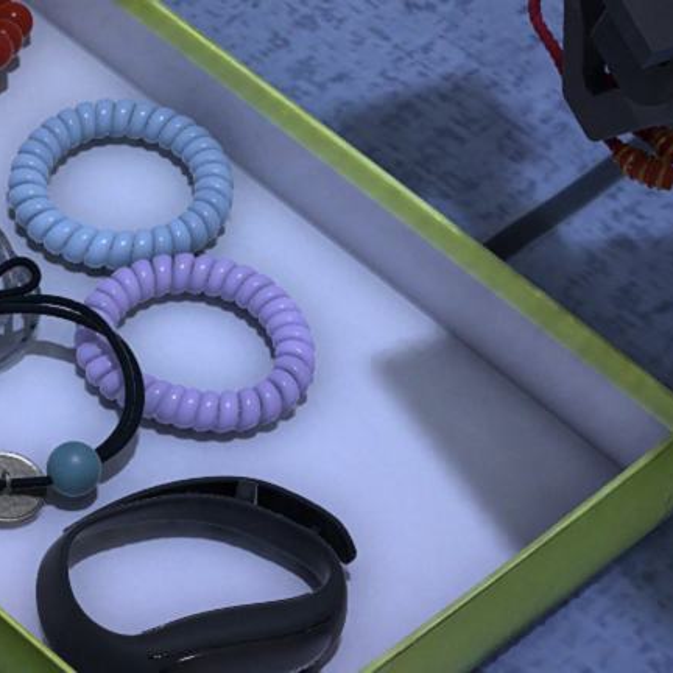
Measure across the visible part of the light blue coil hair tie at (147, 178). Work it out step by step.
Physical size ≈ 5.5 cm
Edges: (9, 197), (230, 168)
Size in the image = sqrt((230 - 9)^2 + (197 - 168)^2) = 223 px
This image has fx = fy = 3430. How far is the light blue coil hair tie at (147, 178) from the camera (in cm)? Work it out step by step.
Depth = focal length * physical size / size in the image = 3430 * 5.5 / 223 = 84.6 cm
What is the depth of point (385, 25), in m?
0.89
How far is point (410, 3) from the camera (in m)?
0.90
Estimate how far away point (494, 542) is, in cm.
77.2
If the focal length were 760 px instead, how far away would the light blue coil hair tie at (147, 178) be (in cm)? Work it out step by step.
Depth = focal length * physical size / size in the image = 760 * 5.5 / 223 = 18.7 cm
